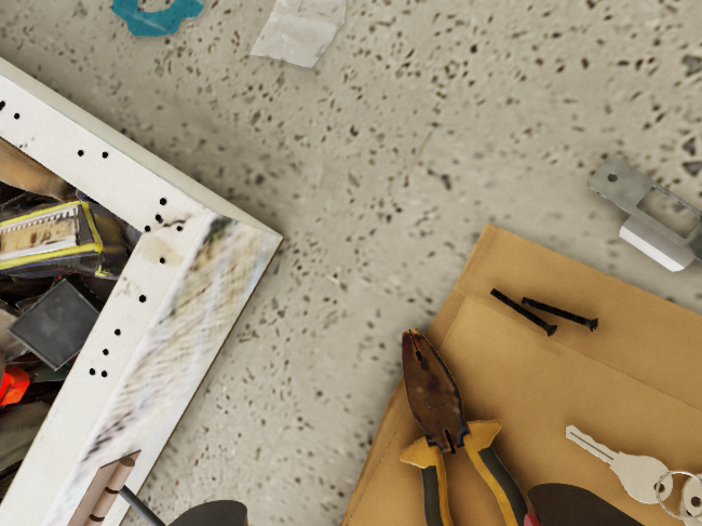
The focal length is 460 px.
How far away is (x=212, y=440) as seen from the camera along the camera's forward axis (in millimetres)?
280

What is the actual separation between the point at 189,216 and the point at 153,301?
41 mm

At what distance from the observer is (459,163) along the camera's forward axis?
0.837 feet

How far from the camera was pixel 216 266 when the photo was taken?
226 mm

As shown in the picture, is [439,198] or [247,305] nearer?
[439,198]

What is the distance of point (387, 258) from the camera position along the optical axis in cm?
26.1

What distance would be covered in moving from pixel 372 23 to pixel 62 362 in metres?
0.256

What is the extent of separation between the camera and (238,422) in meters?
0.276

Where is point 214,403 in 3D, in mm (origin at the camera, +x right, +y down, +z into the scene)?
(-85, 88, 282)

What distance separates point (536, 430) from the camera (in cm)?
21.9

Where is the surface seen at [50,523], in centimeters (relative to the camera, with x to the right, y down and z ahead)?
(-14.6, 12.6, 21.5)

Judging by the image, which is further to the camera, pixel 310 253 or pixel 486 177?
pixel 310 253

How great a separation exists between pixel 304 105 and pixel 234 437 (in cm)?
20.5

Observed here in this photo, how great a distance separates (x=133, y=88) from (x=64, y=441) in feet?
0.742

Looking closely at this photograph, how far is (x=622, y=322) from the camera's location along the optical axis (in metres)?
0.221

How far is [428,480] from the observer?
206 mm

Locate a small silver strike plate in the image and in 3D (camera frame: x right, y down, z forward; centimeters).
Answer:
[663,250], at (15.0, -0.6, 21.8)

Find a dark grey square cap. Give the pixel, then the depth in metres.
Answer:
(44, 325), 0.246 metres

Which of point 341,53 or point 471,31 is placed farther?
point 341,53
